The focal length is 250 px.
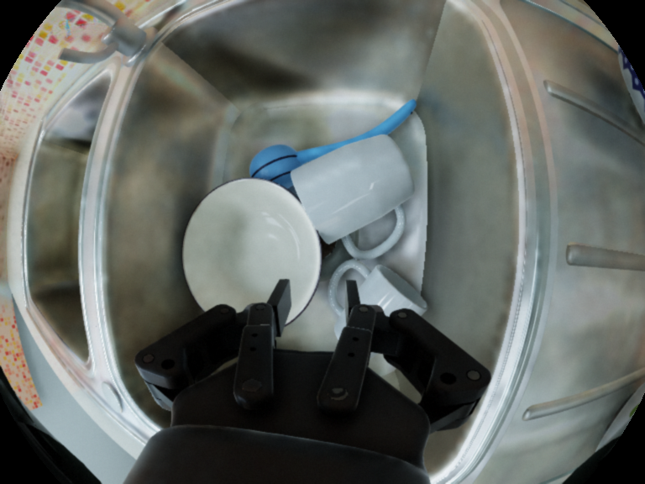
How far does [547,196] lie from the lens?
83mm

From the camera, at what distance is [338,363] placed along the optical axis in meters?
0.074

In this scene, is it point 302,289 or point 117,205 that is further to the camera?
point 302,289

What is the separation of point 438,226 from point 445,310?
0.268 feet

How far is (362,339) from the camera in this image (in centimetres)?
8.6

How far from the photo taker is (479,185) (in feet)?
0.425

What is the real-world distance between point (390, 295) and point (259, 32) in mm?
274

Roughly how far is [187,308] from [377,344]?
0.238 metres

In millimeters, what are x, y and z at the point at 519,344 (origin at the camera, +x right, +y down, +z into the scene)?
(99, 52, 88)

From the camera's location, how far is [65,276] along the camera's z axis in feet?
1.197

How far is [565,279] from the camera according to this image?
0.278 ft

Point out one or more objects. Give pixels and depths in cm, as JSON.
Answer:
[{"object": "sink tap", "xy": [129, 44], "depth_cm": 12.9}]

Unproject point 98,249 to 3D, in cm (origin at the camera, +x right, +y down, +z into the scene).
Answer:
(-19.5, 0.7, 15.1)

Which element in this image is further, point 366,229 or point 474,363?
point 366,229

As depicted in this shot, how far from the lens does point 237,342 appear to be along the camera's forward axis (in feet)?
0.370

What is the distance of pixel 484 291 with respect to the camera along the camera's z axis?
11.8 centimetres

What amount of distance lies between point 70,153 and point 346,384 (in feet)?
2.385

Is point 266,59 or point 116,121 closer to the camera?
point 116,121
